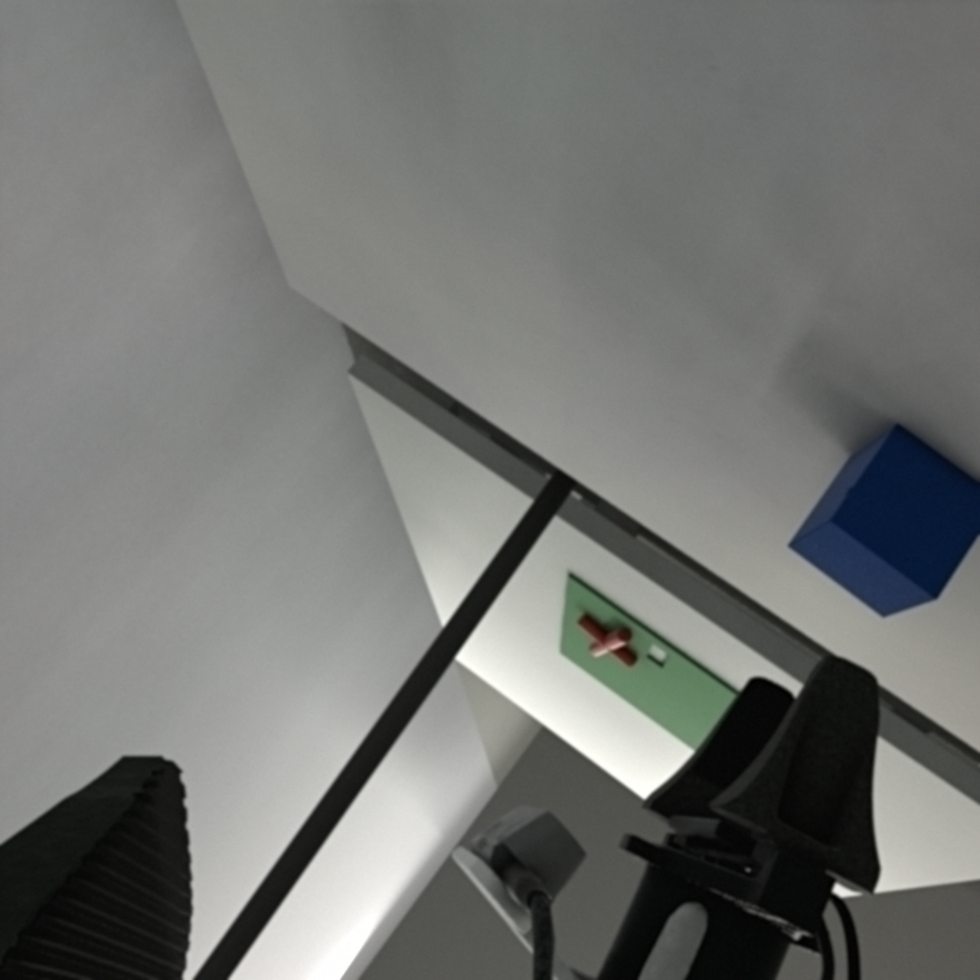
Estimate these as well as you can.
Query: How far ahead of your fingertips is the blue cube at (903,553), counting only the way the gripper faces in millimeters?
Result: 317
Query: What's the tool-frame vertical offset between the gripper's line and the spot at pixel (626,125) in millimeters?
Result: 61 up
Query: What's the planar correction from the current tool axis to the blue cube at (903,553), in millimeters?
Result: 143 to the right and 91 down
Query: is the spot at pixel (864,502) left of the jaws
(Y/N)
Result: N
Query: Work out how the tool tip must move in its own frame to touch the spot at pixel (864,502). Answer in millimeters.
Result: 130 to the right, 74 down and 326 forward
